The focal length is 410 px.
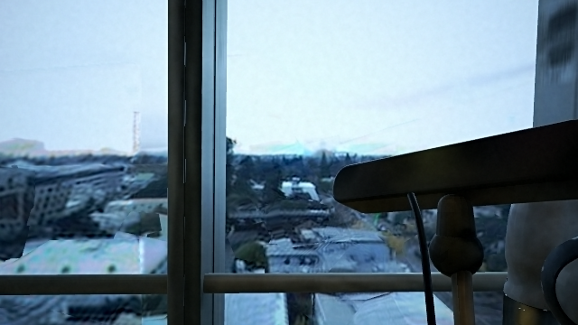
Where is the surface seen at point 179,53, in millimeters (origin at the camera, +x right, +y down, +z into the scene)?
(-194, -192, 718)

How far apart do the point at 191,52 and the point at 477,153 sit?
59.6cm

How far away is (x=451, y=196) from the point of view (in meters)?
0.235

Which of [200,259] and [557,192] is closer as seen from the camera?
[557,192]

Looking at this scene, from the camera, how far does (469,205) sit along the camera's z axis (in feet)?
0.759

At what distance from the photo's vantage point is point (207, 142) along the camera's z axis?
0.804 meters

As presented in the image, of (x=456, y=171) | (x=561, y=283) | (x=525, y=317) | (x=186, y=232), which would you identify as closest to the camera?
(x=456, y=171)

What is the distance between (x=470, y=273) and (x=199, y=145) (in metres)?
0.576

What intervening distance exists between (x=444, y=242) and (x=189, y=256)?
0.591 m

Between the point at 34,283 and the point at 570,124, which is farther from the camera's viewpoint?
the point at 34,283

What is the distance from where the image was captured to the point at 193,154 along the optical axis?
0.729 metres

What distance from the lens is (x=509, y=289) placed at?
1.562 feet

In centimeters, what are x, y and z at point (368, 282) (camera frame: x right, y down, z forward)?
(15.6, 23.4, 79.7)

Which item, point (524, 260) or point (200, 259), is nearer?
point (524, 260)

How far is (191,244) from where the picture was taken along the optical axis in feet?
2.422

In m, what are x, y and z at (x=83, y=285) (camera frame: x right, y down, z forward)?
(-0.384, 0.230, 0.761)

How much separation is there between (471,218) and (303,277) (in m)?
0.600

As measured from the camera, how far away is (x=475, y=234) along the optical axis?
0.230 m

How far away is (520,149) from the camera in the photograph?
20.7 centimetres

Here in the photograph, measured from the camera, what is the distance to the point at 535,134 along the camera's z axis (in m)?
0.204

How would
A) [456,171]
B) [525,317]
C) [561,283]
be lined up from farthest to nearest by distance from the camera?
1. [525,317]
2. [561,283]
3. [456,171]

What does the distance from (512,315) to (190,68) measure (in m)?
0.607

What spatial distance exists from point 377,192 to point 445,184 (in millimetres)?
52
